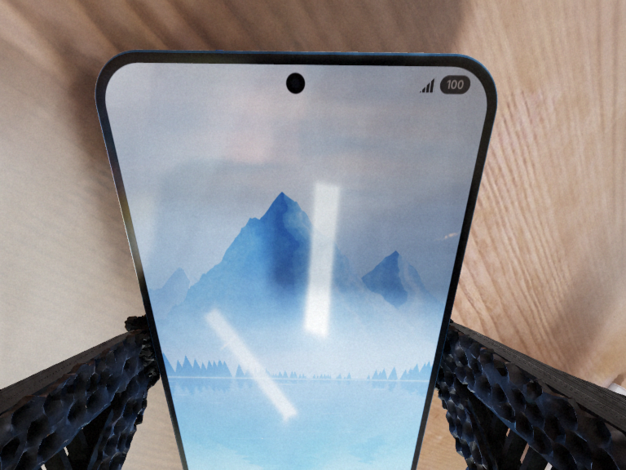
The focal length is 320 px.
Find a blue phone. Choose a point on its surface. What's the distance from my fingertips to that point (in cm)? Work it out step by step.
Where the fingertips would meet: pixel (298, 343), depth ~ 9.1 cm
Blue phone: pixel (219, 179), depth ~ 6.5 cm
Ahead = object depth - fingertip depth = 6.5 - 9.1 = -2.6 cm
Right of the fingertips ~ -1.5 cm
Down from the fingertips ~ -4.2 cm
Distance = sqrt(ahead**2 + right**2 + down**2) = sqrt((-2.6)**2 + (-1.5)**2 + (-4.2)**2) = 5.2 cm
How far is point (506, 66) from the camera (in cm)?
15.7
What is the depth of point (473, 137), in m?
0.061
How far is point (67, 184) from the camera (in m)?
0.097
